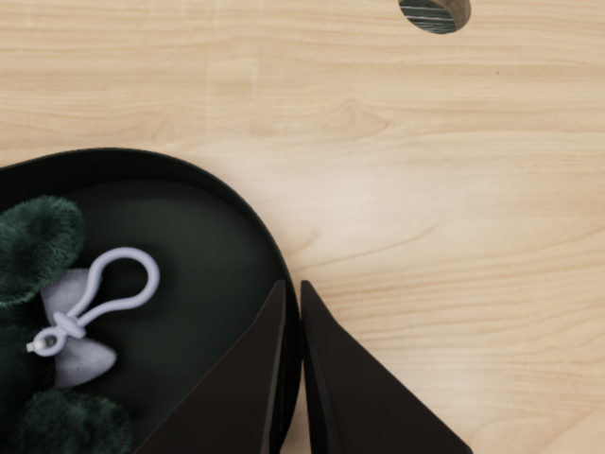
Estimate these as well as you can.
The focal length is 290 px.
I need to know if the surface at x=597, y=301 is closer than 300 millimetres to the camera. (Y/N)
Y
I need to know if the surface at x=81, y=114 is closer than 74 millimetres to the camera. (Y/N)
N
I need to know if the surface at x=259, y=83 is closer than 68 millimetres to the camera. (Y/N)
N
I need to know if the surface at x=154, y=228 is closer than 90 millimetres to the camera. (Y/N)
N
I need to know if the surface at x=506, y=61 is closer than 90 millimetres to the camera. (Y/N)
N
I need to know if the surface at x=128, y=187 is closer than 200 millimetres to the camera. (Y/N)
Y
